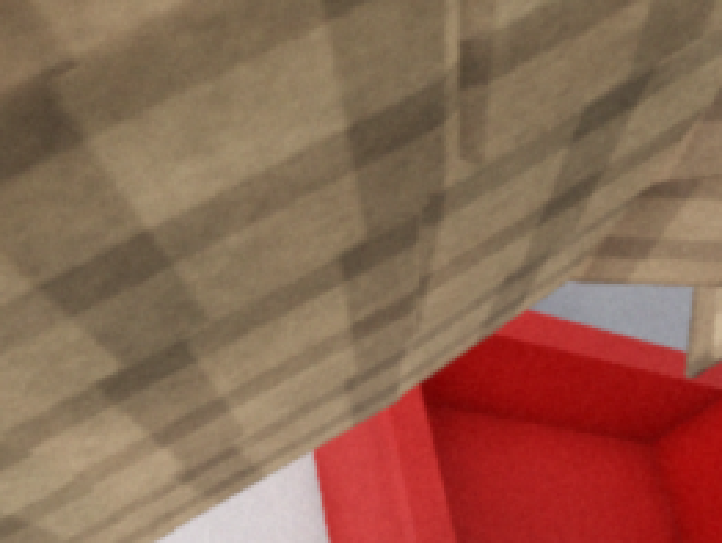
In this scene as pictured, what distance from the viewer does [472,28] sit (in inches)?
5.80

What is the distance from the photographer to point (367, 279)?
0.690 ft

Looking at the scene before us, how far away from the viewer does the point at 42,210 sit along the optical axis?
0.134 meters

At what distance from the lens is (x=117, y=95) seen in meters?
0.121

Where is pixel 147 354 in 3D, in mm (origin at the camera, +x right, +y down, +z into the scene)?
(-31, 12, 187)

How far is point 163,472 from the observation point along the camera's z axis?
0.256 metres

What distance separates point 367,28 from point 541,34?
0.107 ft

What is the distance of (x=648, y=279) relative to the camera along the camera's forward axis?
341 millimetres

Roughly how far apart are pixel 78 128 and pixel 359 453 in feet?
1.531

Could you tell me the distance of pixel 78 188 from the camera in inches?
5.26

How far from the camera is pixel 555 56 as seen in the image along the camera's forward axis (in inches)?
6.55

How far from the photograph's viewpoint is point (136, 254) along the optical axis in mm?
155

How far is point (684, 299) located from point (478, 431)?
22.7cm

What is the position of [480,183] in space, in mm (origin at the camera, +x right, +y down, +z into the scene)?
(19, -14, 196)

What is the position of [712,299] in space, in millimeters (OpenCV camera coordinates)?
(114, 9, 392)
